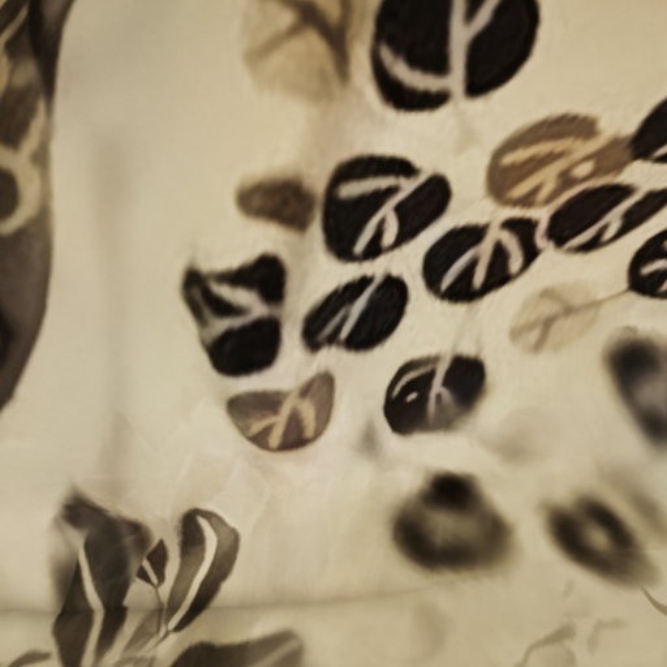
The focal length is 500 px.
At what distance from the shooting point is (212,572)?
0.328ft

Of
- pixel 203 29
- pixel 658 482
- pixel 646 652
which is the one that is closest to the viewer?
pixel 203 29

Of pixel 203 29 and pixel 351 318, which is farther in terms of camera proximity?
pixel 351 318

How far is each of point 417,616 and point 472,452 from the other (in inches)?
1.30

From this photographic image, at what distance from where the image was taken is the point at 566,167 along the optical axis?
3.15 inches

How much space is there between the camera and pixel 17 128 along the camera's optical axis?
0.065 meters

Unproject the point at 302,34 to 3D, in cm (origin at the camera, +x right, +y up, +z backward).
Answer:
(-0.4, 3.8, -6.3)

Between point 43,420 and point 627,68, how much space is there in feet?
0.324

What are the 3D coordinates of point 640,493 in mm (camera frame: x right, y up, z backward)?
(64, -33, -104)

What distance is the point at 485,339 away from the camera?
0.331ft

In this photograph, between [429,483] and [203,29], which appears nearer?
[203,29]

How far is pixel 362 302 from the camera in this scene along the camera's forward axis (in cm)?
8.8

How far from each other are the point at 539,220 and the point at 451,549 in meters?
0.065

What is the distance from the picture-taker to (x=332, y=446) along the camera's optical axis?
0.093 m

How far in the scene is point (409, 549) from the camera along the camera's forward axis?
0.100 metres

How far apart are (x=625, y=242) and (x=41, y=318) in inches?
3.92

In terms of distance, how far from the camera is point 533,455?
0.106m

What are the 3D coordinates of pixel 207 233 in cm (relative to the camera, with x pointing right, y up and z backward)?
(-1.8, 1.4, -7.1)

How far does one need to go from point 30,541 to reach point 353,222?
0.088m

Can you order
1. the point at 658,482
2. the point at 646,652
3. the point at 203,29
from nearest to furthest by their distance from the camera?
the point at 203,29 < the point at 646,652 < the point at 658,482

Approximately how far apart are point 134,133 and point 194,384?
3.7cm

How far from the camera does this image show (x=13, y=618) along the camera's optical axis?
4.10 inches
